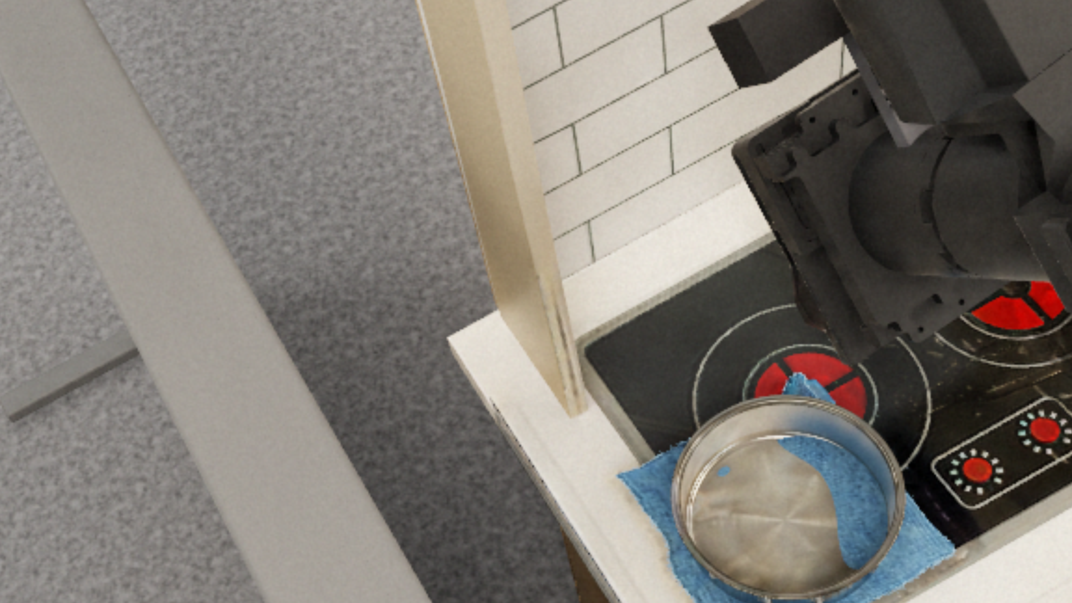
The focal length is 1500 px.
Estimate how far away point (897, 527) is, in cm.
63.2
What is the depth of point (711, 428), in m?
0.673
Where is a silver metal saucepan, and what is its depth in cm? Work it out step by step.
Position in the image: (775, 544)
Endpoints: (733, 598), (904, 511)
Apparent size = √((904 - 733)² + (598 - 511)²) = 192 px
True size ≈ 8.1 cm
Distance = focal length · true size / apparent size = 1500 · 8.1 / 192 = 63.3 cm
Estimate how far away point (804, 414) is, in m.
0.676
